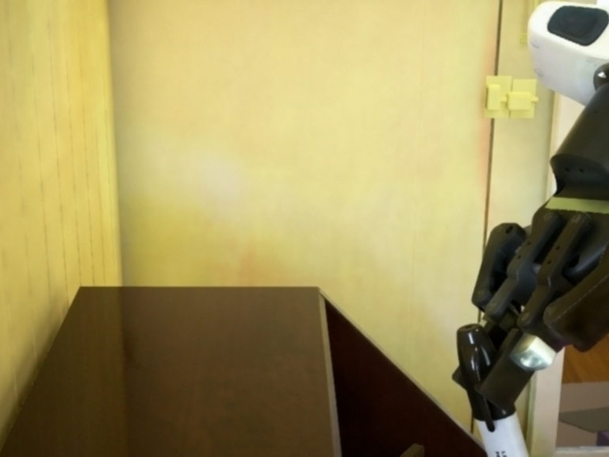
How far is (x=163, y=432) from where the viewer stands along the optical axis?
2.842ft

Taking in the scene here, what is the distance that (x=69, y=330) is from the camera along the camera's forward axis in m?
1.059

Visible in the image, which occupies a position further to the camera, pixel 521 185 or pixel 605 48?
pixel 521 185

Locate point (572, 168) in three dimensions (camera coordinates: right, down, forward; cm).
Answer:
(14.2, -3.2, 55.2)

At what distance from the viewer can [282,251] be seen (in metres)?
1.627

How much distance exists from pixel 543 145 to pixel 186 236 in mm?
562

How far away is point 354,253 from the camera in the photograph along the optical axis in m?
1.628

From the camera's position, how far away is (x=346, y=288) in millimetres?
1647

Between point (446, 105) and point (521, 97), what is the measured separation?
110 mm

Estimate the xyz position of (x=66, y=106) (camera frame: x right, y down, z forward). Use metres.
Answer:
(-0.276, -0.141, 1.205)

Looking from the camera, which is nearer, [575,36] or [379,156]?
[575,36]

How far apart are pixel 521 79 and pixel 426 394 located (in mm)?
556

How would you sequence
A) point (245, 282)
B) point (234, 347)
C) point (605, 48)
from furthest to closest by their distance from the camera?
point (245, 282) → point (234, 347) → point (605, 48)

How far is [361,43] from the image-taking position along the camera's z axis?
152.3cm

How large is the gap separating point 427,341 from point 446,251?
6.10 inches

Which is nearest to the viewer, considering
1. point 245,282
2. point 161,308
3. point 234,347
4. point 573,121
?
point 234,347

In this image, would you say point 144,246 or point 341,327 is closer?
point 341,327

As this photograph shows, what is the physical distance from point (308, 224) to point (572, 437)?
1.859 ft

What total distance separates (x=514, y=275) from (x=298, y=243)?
3.518ft

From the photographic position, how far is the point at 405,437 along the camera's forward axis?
1224 millimetres

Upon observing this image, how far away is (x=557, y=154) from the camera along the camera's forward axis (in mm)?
557

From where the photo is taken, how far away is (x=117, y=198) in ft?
5.235

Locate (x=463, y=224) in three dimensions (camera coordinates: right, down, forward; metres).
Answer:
(0.245, -0.006, 1.611)
